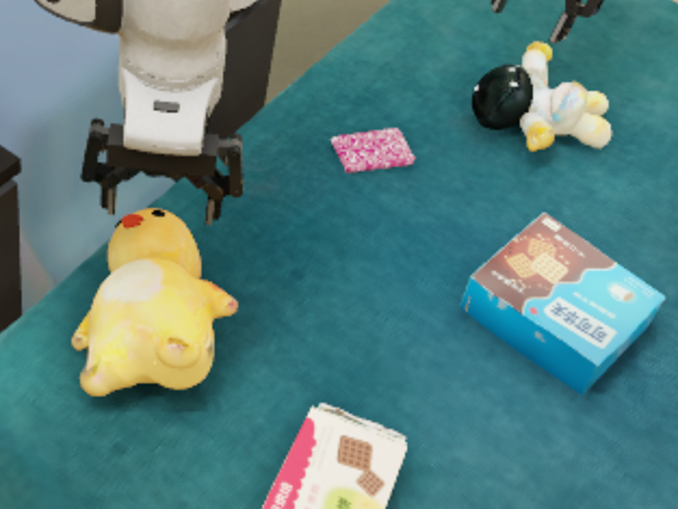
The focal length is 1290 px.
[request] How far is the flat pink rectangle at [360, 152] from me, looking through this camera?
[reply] ~154 cm
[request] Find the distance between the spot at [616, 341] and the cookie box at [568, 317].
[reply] ~5 cm
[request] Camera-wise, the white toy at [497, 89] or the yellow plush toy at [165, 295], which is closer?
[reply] the yellow plush toy
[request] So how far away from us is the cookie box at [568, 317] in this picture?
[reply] ~136 cm
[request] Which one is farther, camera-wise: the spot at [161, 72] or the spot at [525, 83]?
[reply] the spot at [525, 83]
